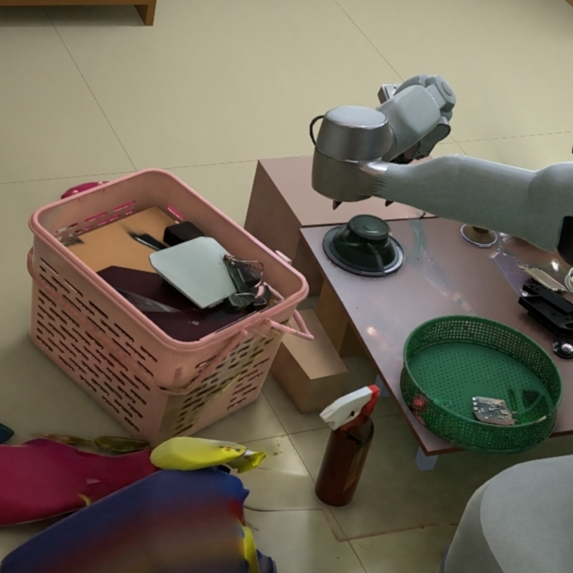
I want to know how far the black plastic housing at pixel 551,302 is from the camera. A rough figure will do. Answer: 2.6m, roughly.
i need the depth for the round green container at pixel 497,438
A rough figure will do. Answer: The camera is 2.2m from the round green container at pixel 497,438.
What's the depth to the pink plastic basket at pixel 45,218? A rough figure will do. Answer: Roughly 2.4m from the viewpoint.
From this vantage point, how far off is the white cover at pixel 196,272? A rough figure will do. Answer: 2.4m.
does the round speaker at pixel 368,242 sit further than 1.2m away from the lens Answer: yes
